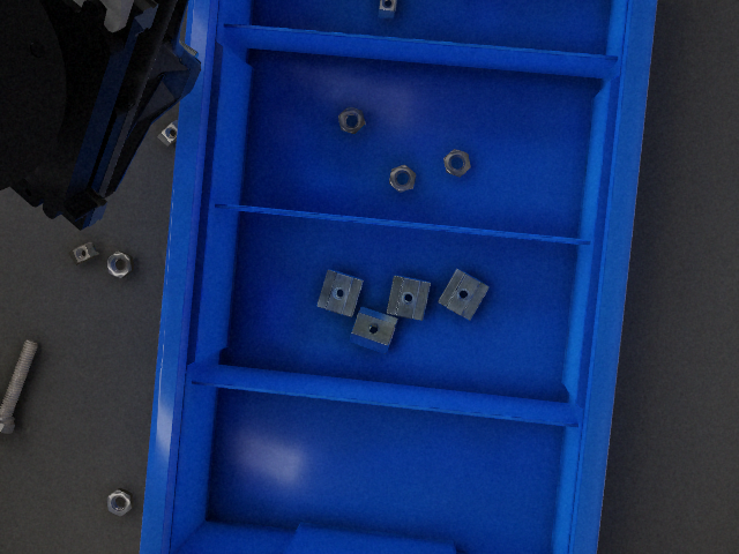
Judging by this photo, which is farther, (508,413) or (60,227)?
(60,227)

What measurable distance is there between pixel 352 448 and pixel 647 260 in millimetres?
177

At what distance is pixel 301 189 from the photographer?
57.3cm

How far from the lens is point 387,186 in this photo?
569 millimetres

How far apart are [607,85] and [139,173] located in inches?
9.60

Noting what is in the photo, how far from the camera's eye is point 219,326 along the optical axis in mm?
557

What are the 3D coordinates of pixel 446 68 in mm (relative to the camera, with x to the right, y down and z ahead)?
(38, -104, 564)

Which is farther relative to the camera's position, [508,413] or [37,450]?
[37,450]

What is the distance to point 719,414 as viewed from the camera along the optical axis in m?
0.564

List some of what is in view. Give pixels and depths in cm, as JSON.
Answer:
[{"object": "silver screw", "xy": [9, 425], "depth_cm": 58.8}, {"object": "hex nut", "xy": [348, 110], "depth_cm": 56.3}, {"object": "small nut", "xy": [349, 301], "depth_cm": 56.5}, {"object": "silver ring shaped nut", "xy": [394, 178], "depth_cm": 56.3}]

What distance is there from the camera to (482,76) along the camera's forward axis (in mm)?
562

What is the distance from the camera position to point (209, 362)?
1.832 ft

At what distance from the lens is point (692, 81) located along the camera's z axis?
0.558 metres

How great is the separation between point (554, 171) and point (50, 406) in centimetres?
29.0

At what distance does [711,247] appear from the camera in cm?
56.0

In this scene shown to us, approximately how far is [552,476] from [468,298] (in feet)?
0.329

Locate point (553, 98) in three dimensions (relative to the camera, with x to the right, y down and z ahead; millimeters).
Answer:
(92, -89, 559)

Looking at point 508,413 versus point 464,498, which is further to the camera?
point 464,498
